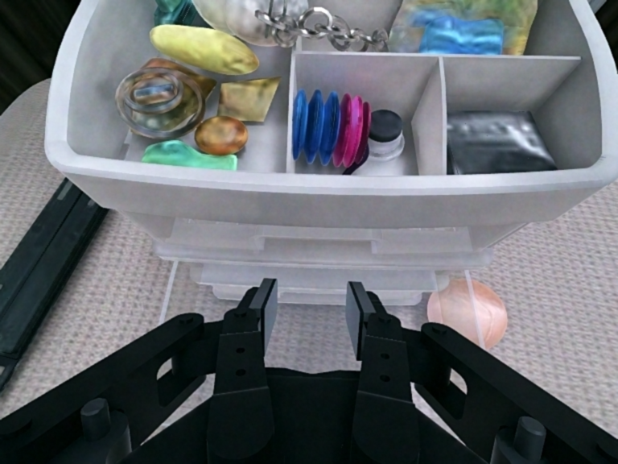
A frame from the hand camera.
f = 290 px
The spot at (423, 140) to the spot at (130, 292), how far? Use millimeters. 311 mm.
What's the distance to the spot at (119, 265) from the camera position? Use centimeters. 31.2 cm.
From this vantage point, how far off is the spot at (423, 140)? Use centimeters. 12.6 cm.
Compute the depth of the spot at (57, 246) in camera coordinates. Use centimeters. 30.4 cm.
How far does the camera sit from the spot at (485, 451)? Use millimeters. 78 mm.
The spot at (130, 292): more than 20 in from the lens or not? No.
